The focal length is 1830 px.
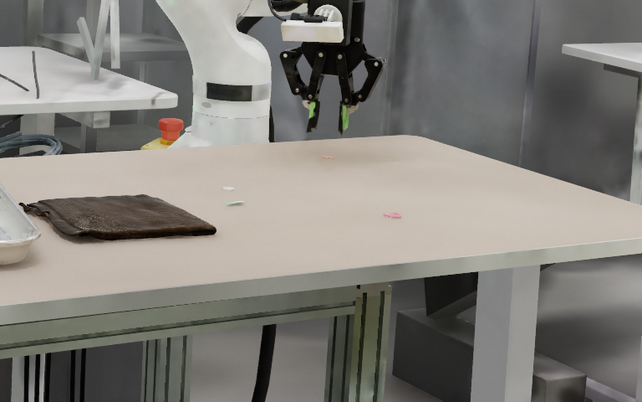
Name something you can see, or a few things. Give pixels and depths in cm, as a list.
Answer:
- dark brown folded cloth (160, 218): 195.2 cm

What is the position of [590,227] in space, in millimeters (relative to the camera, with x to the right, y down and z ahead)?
(308, 30, 2092)

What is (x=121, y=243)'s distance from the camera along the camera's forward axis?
1879mm

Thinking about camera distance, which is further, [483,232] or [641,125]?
[641,125]

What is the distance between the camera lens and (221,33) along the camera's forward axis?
2.54 meters

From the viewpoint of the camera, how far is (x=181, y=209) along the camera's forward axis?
2.00 m

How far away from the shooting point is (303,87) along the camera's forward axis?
237.7 centimetres

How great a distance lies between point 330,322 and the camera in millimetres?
2556

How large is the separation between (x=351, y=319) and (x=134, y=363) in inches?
44.73

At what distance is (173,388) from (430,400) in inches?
52.77

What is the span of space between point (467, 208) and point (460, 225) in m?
0.09

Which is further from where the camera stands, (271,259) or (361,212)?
(361,212)

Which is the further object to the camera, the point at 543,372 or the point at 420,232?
the point at 543,372

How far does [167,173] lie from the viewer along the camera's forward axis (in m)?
2.23

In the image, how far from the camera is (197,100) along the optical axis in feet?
8.54

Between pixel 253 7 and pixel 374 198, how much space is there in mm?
504

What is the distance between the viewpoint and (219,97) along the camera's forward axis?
2575mm

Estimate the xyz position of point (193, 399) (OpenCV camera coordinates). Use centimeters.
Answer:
(-28.9, 44.9, 415.8)
